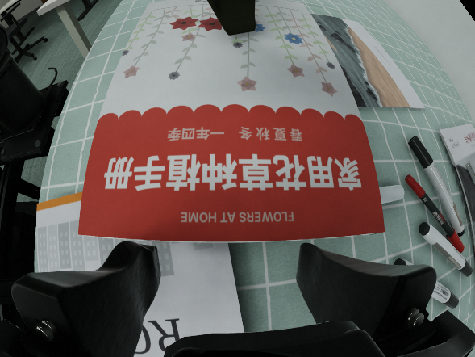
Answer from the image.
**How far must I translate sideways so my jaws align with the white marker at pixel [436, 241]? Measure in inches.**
8.6 in right

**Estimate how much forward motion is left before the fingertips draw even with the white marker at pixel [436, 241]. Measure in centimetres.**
2.2 cm

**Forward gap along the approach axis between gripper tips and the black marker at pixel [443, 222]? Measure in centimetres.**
3.3 cm

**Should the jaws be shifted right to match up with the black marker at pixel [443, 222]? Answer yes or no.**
yes

